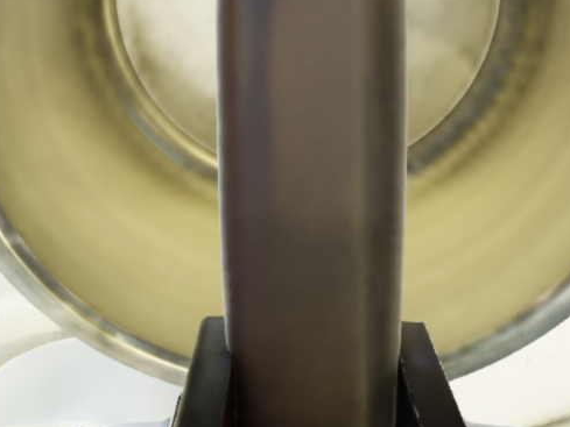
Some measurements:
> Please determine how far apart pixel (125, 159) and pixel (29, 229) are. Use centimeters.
6.7
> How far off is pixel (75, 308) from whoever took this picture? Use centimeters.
18.0
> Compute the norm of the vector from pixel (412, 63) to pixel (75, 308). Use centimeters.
14.5
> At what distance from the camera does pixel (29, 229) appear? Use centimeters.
17.4
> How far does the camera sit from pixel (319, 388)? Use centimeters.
9.6
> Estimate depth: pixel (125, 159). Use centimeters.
23.5
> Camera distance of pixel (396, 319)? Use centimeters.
9.9
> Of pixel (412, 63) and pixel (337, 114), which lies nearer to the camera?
pixel (337, 114)
